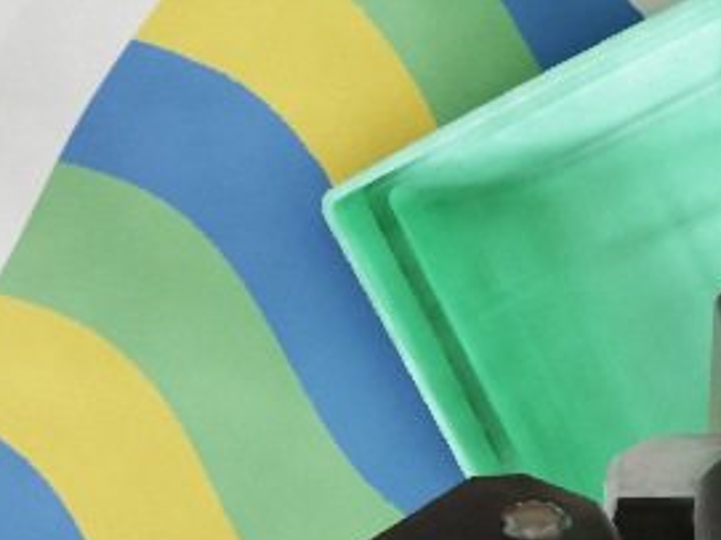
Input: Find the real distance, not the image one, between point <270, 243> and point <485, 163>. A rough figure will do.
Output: Around 4cm.
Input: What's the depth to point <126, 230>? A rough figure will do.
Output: Around 29cm.
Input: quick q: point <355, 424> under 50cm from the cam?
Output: Yes.
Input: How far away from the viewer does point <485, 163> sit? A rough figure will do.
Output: Around 27cm.
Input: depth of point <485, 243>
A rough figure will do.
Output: Around 28cm.
